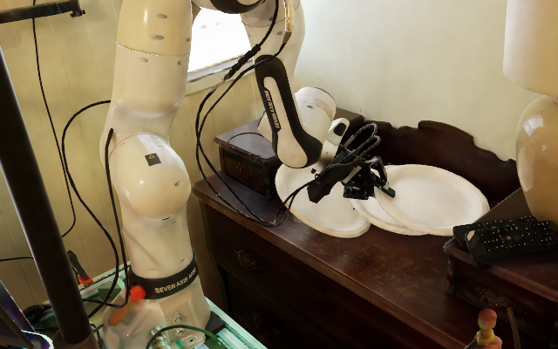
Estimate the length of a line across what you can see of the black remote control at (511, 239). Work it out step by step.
Actual span ≈ 5.5 cm
Edge pixels: (509, 225), (514, 255)
Span in pixels = √((514 - 509)² + (255 - 225)²) = 30 px
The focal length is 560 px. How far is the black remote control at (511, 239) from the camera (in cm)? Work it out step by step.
Distance from the camera = focal length × actual span / span in pixels = 560 × 5.5 / 30 = 102.7 cm
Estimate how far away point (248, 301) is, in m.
1.67
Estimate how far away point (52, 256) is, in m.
0.54
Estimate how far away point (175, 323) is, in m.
1.00
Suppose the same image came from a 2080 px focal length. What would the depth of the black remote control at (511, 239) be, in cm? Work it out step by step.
Distance from the camera = focal length × actual span / span in pixels = 2080 × 5.5 / 30 = 381.3 cm
